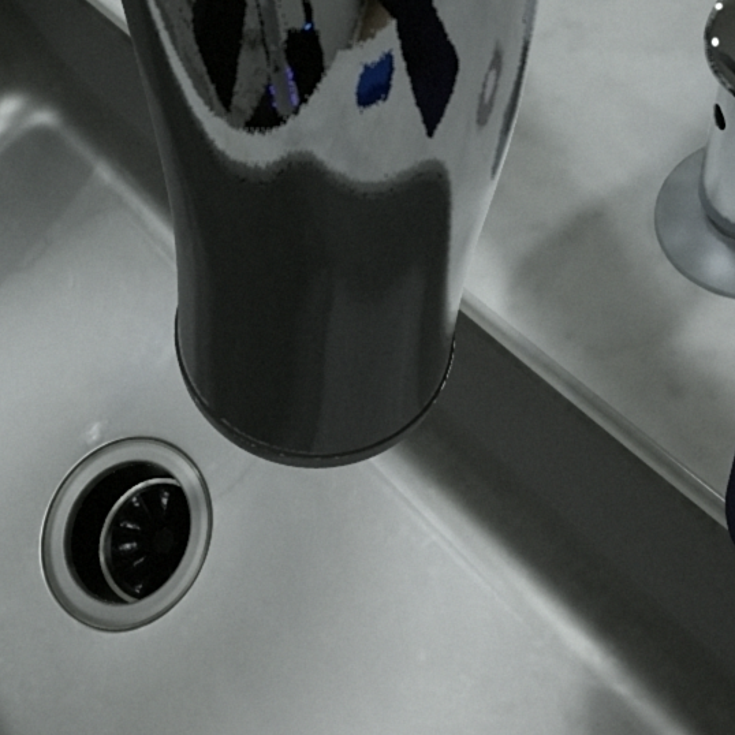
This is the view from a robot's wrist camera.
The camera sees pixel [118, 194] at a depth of 23.8 inches.
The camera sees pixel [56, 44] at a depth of 22.2 inches.
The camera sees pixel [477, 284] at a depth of 9.8 inches.
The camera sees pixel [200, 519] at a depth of 20.5 inches.
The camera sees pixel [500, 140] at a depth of 3.1 inches.
